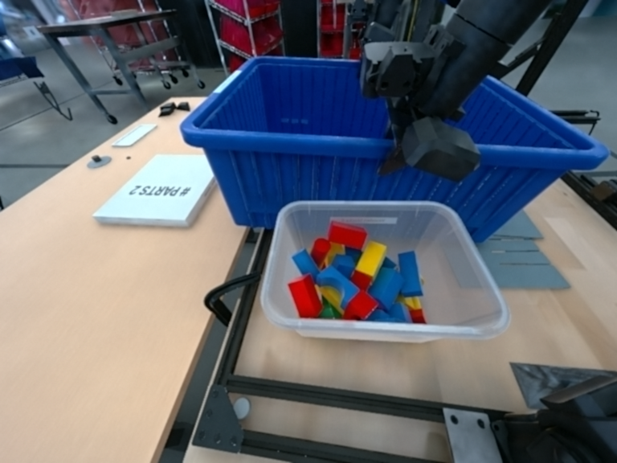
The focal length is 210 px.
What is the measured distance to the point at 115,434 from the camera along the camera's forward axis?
28.5cm

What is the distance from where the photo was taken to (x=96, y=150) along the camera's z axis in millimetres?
828

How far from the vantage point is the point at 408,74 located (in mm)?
175

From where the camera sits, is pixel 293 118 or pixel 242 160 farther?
pixel 293 118

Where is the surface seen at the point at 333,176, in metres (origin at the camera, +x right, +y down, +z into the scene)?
(0.037, -0.084, 0.326)

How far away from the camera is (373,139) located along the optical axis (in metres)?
0.275

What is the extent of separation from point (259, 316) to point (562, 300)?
0.518 meters

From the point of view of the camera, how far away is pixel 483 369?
12.04 inches

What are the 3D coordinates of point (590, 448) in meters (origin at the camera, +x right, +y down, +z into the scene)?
(0.200, 0.154, 0.152)

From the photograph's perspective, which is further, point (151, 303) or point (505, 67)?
point (151, 303)

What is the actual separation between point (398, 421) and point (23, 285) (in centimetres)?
73.8

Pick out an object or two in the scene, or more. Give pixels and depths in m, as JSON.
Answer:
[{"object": "red block", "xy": [355, 306], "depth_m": 0.273}, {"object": "blue block plank", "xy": [410, 268], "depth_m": 0.342}, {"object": "white flat rectangle", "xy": [136, 137], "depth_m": 0.883}, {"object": "blue block arch", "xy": [331, 277], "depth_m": 0.301}, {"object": "white printed box", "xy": [155, 194], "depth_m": 0.580}]

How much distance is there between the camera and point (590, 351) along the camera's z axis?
1.027ft

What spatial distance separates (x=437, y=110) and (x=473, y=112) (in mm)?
413

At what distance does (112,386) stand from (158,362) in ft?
0.210

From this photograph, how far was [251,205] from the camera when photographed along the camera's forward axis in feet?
1.277

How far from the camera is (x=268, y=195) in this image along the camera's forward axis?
37.0 centimetres

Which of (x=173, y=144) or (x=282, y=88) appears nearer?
(x=282, y=88)
